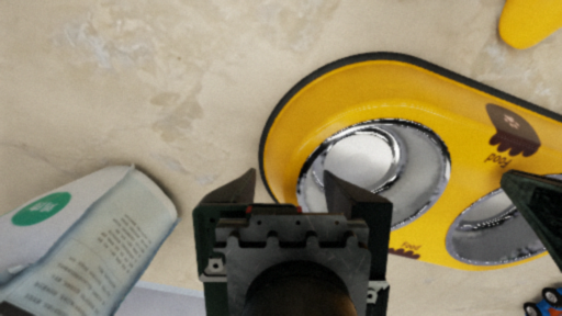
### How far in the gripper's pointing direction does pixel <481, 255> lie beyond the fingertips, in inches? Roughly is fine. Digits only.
1

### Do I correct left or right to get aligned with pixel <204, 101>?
left

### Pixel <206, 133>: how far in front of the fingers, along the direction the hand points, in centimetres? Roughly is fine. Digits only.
2

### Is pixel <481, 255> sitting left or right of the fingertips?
right

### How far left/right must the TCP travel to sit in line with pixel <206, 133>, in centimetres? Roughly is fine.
left by 8

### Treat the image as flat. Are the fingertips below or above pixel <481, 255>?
above

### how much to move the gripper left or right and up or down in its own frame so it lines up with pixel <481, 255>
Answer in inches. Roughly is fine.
right by 9; down by 4

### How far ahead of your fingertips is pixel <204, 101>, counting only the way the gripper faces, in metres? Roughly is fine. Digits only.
0.01

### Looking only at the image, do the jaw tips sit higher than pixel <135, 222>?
yes

